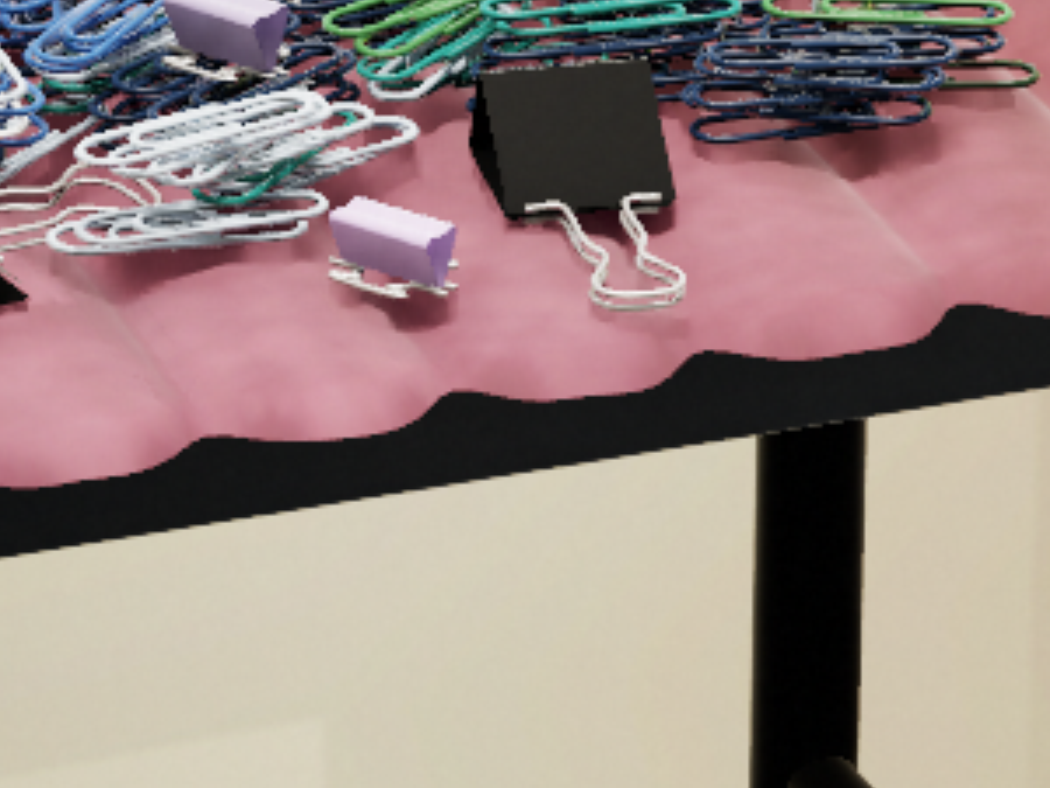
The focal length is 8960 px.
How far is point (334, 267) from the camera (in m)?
1.00
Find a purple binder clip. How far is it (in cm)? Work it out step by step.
Pixel: (425, 243)
Edges: (332, 236), (458, 268)
Span in pixels = sqrt((458 - 332)^2 + (268 - 236)^2) = 130 px
Real span ≈ 1.4 cm
Depth = focal length * real span / span in pixels = 8960 * 1.4 / 130 = 96.5 cm
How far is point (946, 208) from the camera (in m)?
1.02
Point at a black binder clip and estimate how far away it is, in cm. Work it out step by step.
Pixel: (565, 162)
Edges: (493, 199), (671, 178)
Span in pixels = sqrt((671 - 493)^2 + (199 - 178)^2) = 179 px
Real span ≈ 2.0 cm
Depth = focal length * real span / span in pixels = 8960 * 2.0 / 179 = 100.1 cm
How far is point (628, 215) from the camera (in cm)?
100.8
